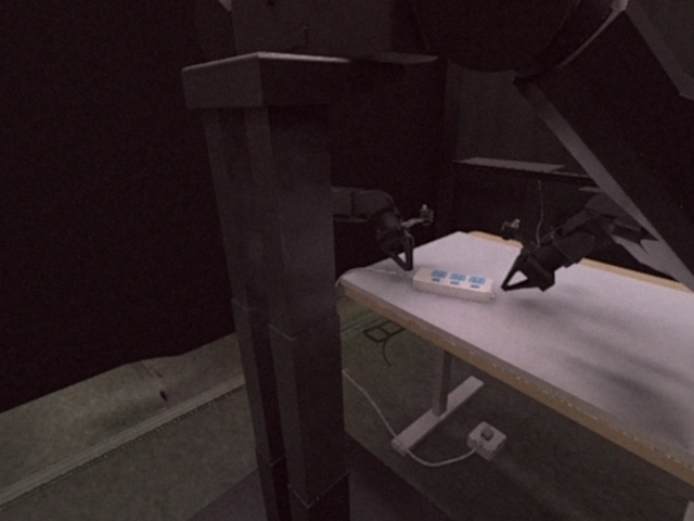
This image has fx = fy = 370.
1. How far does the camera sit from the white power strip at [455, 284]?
about 0.80 m
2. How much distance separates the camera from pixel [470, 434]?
about 1.28 m
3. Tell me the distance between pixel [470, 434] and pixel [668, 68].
about 1.26 m
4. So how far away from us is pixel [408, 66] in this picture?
about 1.79 m
